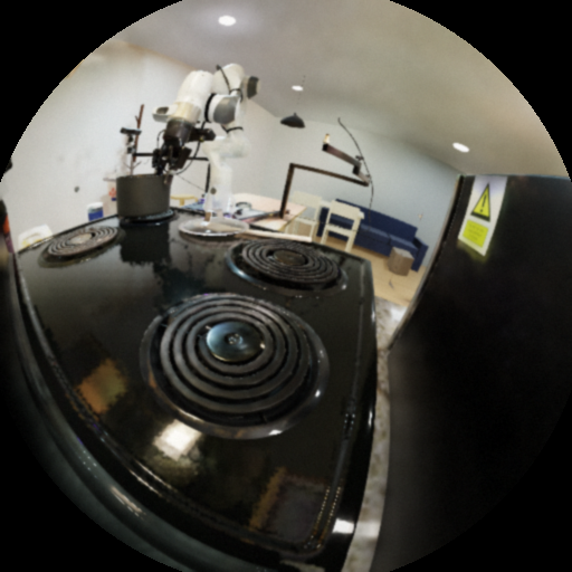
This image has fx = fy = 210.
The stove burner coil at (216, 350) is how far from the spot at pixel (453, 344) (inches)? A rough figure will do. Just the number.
8
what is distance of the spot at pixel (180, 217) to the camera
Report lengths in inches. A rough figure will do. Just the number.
21
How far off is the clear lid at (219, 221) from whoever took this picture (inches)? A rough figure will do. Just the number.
19
